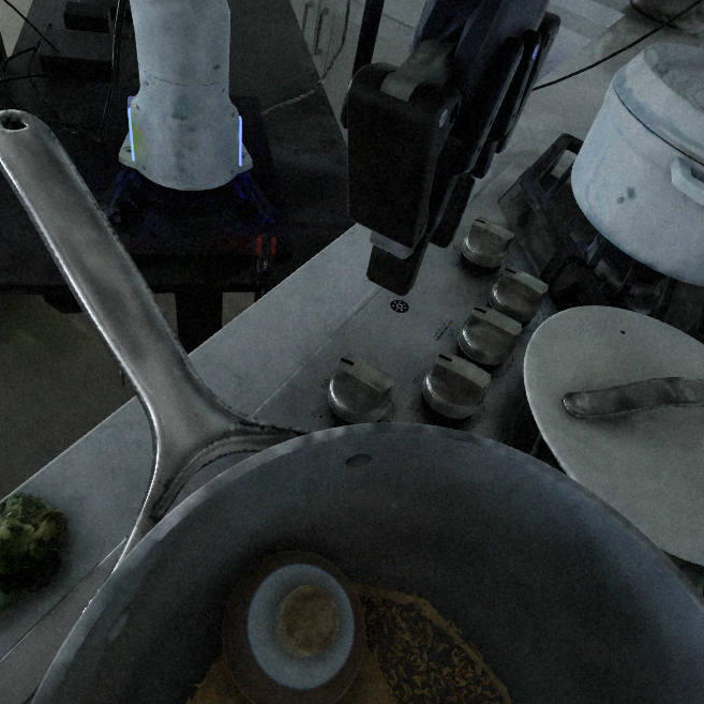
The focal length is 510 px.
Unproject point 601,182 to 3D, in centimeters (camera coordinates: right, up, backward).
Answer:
(23.1, 15.7, -47.3)

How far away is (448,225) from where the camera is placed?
0.842 feet

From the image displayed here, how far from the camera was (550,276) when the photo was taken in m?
0.50

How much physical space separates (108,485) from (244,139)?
743mm

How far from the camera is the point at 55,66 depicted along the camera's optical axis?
2.938ft

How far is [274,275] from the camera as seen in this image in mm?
713

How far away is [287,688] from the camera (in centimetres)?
18.9

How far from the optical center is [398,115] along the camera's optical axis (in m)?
0.14

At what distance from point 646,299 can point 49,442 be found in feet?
4.25

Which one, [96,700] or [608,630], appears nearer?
[96,700]

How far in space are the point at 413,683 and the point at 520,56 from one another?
249 millimetres

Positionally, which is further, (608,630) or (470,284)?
(470,284)

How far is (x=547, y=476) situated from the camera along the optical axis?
179 mm

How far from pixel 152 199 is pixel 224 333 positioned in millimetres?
456

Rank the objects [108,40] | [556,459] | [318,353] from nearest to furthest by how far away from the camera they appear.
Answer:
[556,459] < [318,353] < [108,40]

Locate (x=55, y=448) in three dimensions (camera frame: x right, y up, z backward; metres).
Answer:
(-0.722, -0.234, -1.240)

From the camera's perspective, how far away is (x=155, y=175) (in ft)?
2.26
